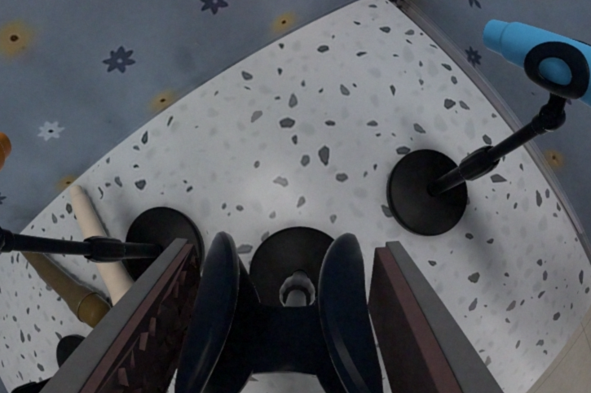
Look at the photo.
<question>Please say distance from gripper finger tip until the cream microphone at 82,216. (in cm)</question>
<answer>Around 38.5 cm, I'd say.</answer>
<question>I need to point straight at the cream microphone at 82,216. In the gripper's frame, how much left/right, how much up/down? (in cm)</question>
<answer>It's 29.6 cm to the left and 9.9 cm down in the gripper's frame.</answer>
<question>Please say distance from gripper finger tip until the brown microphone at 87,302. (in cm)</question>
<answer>Around 36.9 cm, I'd say.</answer>
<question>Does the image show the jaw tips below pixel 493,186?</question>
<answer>Yes.</answer>
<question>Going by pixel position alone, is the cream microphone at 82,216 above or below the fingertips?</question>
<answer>The cream microphone at 82,216 appears above the fingertips in the 2D image.</answer>
